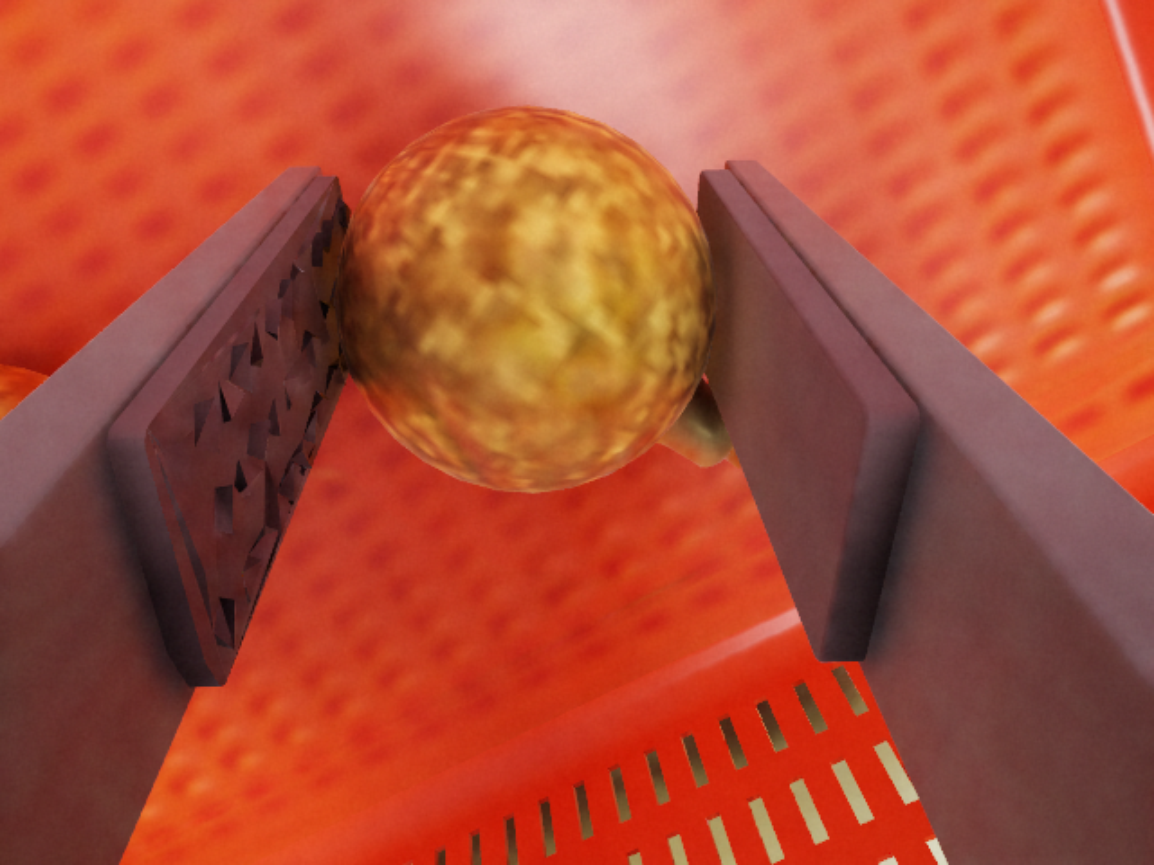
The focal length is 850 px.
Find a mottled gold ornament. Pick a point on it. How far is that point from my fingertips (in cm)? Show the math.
Where the fingertips would meet: at (527, 256), depth ≈ 9.7 cm
Mottled gold ornament: at (460, 282), depth ≈ 7.0 cm
Ahead = object depth - fingertip depth = 7.0 - 9.7 = -2.7 cm
Right of the fingertips ≈ -0.4 cm
Down from the fingertips ≈ 0.8 cm
Total distance = √(ahead² + right² + down²) = √((-2.7)² + (-0.4)² + 0.8²) = 2.8 cm
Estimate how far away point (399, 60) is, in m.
0.130
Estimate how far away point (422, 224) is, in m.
0.072
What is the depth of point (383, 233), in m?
0.074
